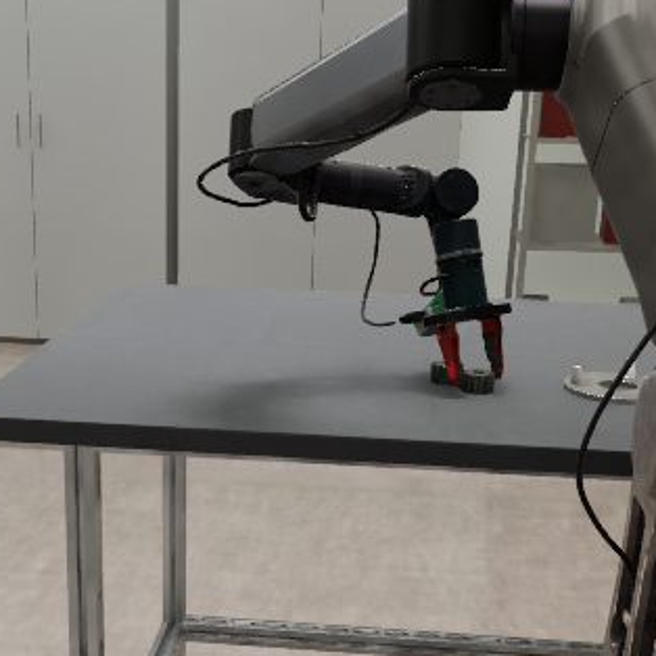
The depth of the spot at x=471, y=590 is 3.12 metres.
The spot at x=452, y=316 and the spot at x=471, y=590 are 1.72 metres apart.
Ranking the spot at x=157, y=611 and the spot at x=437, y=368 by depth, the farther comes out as the spot at x=157, y=611.
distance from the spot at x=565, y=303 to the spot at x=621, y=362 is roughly 0.43 metres
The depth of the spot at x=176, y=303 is 2.10 metres.
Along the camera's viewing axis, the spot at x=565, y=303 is 2.21 metres out.
